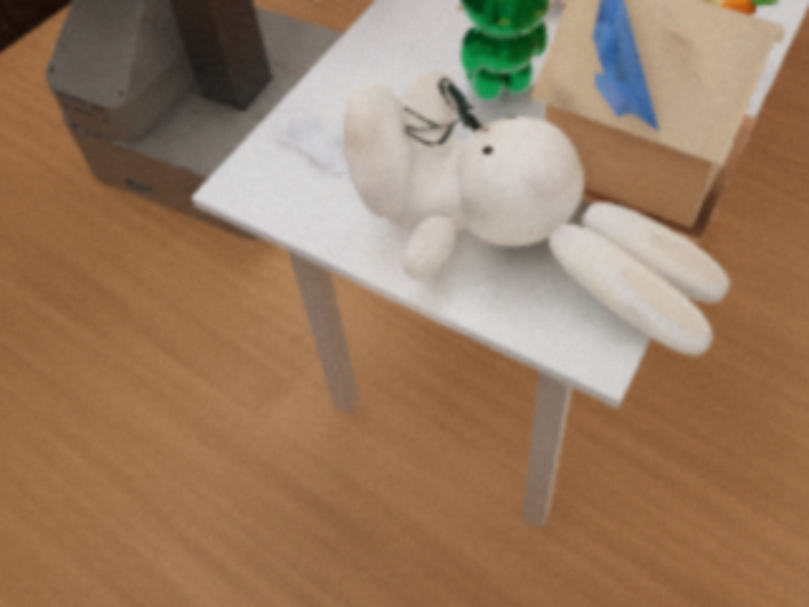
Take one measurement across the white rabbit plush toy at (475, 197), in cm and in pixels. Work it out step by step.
Physical size ≈ 42.3 cm
Opposite edges: (344, 135), (687, 299)
Size in pixels = sqrt((687 - 344)^2 + (299 - 135)^2) = 380 px
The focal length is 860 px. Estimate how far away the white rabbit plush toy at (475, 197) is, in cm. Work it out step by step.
Depth = focal length * physical size / size in pixels = 860 * 42.3 / 380 = 95.7 cm
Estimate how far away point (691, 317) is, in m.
0.94
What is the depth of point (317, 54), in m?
1.97
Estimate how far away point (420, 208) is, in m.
0.99
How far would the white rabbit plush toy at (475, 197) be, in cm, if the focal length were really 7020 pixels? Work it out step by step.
Depth = focal length * physical size / size in pixels = 7020 * 42.3 / 380 = 781.4 cm
